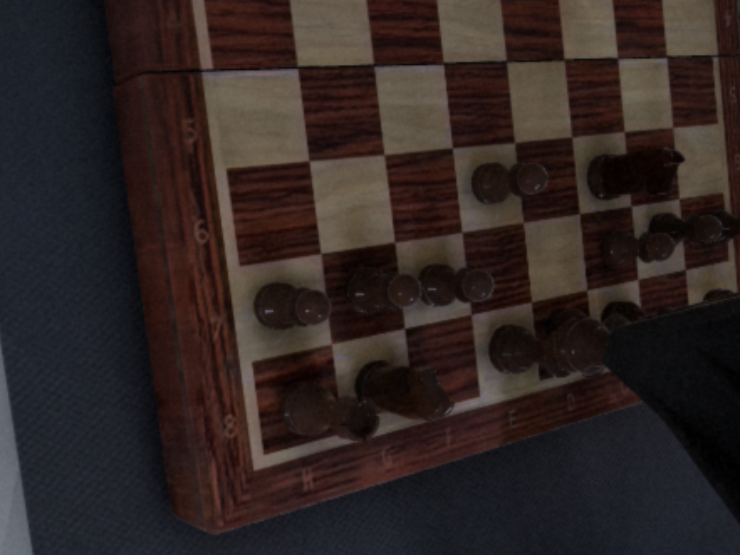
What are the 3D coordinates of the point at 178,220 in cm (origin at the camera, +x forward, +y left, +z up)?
(30.7, 5.7, 1.7)

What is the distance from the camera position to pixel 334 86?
33.9 cm

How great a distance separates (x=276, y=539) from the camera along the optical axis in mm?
357

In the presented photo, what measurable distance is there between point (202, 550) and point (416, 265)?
12.2 cm

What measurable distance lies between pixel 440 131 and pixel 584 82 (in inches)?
3.02

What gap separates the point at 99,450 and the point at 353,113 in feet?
0.450

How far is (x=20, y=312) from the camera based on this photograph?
1.011 ft

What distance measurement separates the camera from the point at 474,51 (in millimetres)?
373

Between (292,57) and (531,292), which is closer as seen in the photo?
(292,57)

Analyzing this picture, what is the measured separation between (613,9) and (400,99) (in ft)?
0.381

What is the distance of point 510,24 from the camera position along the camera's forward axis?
383 mm

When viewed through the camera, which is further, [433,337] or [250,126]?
[433,337]

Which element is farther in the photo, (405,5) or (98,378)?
(405,5)

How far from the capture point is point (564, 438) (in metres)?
0.438

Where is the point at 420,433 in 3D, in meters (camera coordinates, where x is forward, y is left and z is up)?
(0.359, -0.018, -0.055)

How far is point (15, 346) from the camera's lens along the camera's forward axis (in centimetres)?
30.7

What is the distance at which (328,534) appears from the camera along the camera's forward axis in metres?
0.370
